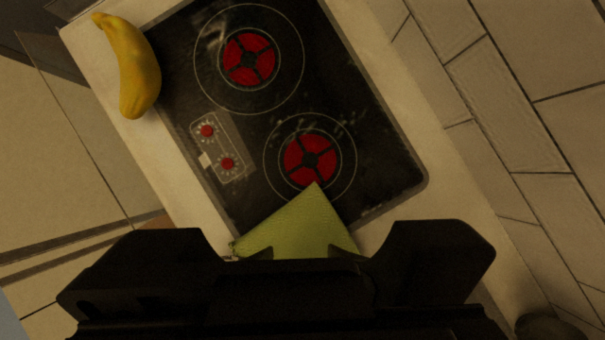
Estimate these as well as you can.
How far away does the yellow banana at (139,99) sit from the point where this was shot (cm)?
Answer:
17.0 centimeters
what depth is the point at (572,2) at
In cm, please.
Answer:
8.4 centimeters
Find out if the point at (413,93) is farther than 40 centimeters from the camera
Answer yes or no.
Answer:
no
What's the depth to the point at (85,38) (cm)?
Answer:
19.3 centimeters
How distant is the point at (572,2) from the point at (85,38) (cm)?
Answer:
35.7 centimeters
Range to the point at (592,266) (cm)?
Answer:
13.5 centimeters
